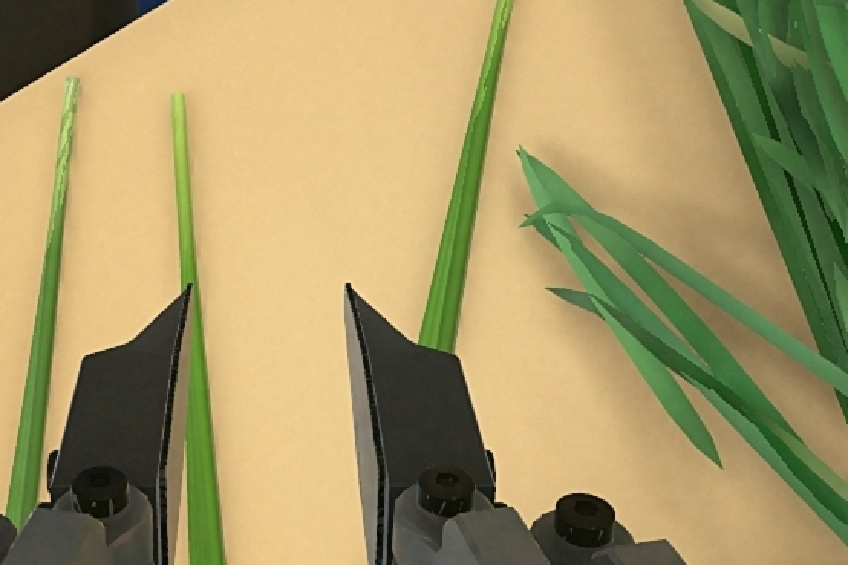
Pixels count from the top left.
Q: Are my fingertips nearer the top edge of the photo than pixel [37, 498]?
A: Yes.
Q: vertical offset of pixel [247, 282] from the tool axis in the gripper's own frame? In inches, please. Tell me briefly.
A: It's 2.8 in down.
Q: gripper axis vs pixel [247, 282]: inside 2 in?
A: no
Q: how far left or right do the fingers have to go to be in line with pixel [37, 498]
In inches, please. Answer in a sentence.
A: Measured sideways from the fingers, the position of pixel [37, 498] is 2.4 in to the left.
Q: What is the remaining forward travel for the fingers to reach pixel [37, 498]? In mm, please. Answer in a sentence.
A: The approach depth from the fingertips to pixel [37, 498] is about 125 mm.
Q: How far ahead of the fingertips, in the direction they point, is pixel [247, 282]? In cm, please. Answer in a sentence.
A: Depth-wise, along the approach, pixel [247, 282] lies in front of the fingers by 14.5 cm.
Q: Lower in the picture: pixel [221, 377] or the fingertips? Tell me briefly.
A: Pixel [221, 377] is lower in the picture.
